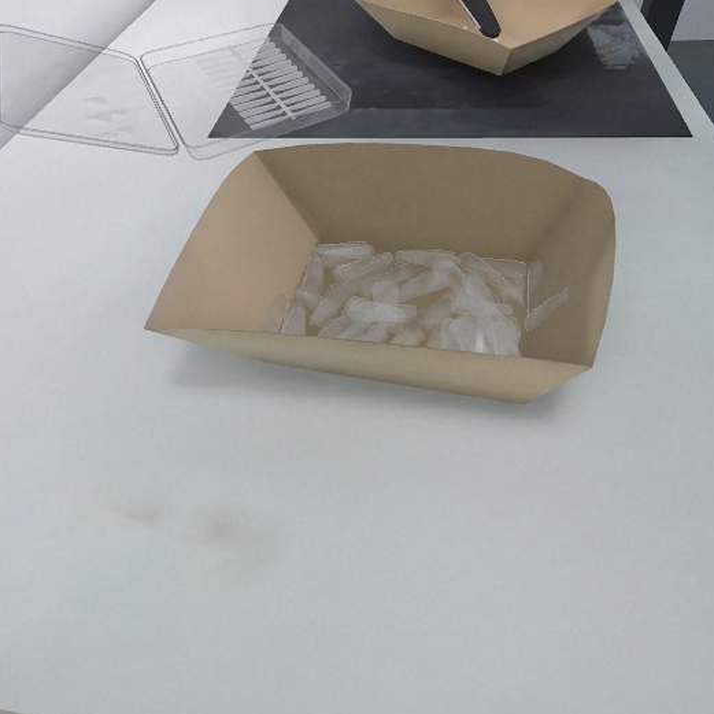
In this image, the clear plastic case at (111,91) is behind the open cardboard box at (332,187) by roughly ten centimetres.
The range from the camera to the surface at (476,17) is forty-four centimetres.
Looking at the surface at (228,180) and the tan paper tray at (439,18), what sits nearer the lens is the surface at (228,180).
